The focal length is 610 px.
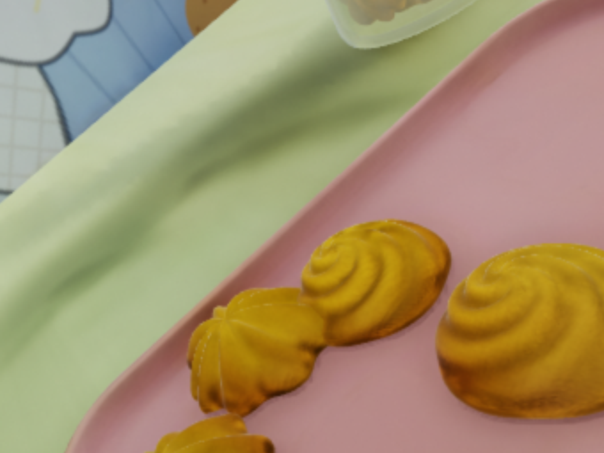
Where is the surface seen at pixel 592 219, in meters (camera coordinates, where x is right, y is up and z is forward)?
(0.062, 0.001, 0.156)

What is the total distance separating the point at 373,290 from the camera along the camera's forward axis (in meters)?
0.156

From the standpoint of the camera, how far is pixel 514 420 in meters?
0.123

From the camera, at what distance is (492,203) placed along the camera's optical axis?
0.177 metres

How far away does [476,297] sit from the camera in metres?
0.132

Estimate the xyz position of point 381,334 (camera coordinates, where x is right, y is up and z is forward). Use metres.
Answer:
(0.017, -0.027, 0.153)

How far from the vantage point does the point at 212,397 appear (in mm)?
159

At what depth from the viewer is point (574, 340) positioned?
0.388ft

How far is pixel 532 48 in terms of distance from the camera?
0.232 m

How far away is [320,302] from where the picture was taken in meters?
0.161

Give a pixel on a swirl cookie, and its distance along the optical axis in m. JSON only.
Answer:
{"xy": [580, 306], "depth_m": 0.121}

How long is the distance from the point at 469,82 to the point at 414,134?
1.05 inches
